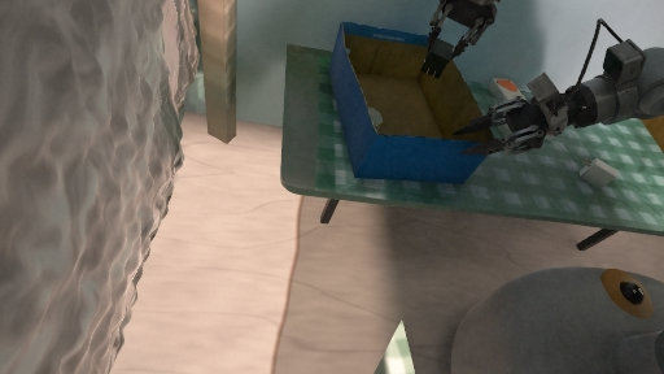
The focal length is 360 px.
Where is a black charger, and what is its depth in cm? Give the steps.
Pixel: (440, 53)
Edge pixels: (429, 75), (446, 41)
Size in pixels = √((446 - 429)² + (75 - 41)²) = 38 px
Actual size ≈ 7.0 cm
Distance from the camera = focal length × actual size / size in pixels = 360 × 7.0 / 38 = 66.3 cm
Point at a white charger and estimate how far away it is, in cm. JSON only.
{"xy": [595, 175], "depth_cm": 80.1}
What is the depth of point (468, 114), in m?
0.703
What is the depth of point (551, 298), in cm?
61.4
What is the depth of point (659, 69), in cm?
52.1
